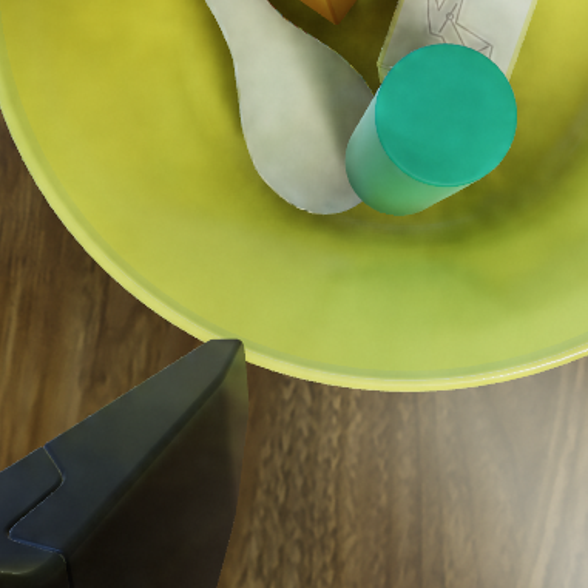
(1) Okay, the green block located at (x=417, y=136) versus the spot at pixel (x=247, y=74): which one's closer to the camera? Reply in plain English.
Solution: Weighing the green block located at (x=417, y=136) against the spot at pixel (x=247, y=74) for camera distance, the nearer is the green block located at (x=417, y=136).
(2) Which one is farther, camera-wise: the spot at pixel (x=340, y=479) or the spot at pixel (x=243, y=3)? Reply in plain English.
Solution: Comparing the spot at pixel (x=340, y=479) with the spot at pixel (x=243, y=3), the object at greater depth is the spot at pixel (x=340, y=479).
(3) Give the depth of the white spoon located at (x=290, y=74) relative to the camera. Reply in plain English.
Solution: Relative to the camera, the white spoon located at (x=290, y=74) sits at a depth of 0.221 metres.
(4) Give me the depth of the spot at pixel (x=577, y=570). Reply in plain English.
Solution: From the viewpoint of this photo, the spot at pixel (x=577, y=570) is 0.238 metres away.
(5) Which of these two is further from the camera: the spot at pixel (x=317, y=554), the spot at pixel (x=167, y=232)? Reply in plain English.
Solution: Seen from the camera, of the spot at pixel (x=317, y=554) and the spot at pixel (x=167, y=232) the further one is the spot at pixel (x=317, y=554).
